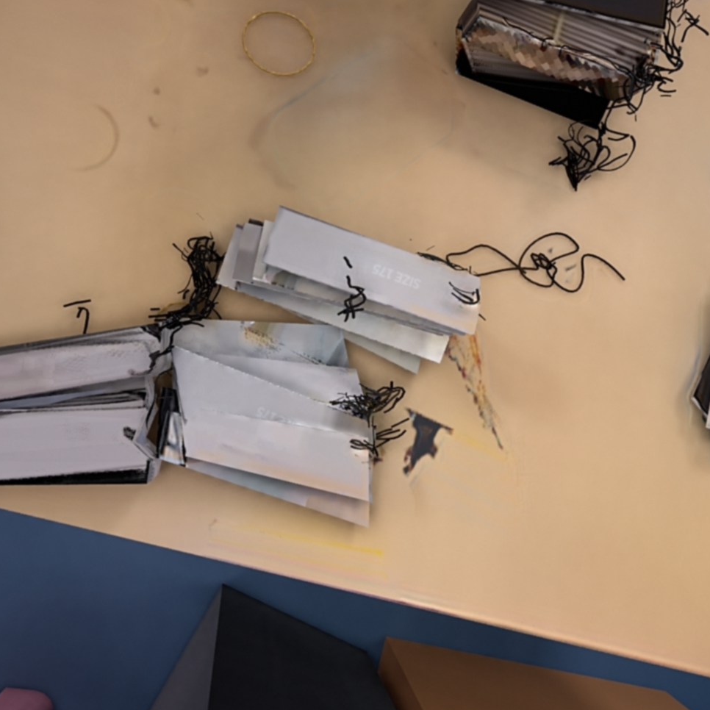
Q1. Which sits closer to the camera, the surface at 518,119 or the surface at 384,615, in this frame?
A1. the surface at 518,119

Q2. Is the surface at 73,195 further away from the camera than the surface at 676,349?
A2. no

Q3. need distance the surface at 549,42 to the surface at 384,615
A3. about 1.017 metres

Q4. What's the z-distance of the surface at 488,109 from the camera?
A4. about 0.482 metres

Q5. In this picture, how far from the camera is the surface at 578,348?
A5. about 0.480 metres

Q6. What distance is there between the surface at 488,109 and the surface at 578,348?
A6. about 0.188 metres

Q7. Checking: how far is the surface at 549,42 from my camera right now?
A7. about 0.422 metres

Q8. How far does the surface at 676,349 sit from the surface at 518,119?
A8. about 0.208 metres

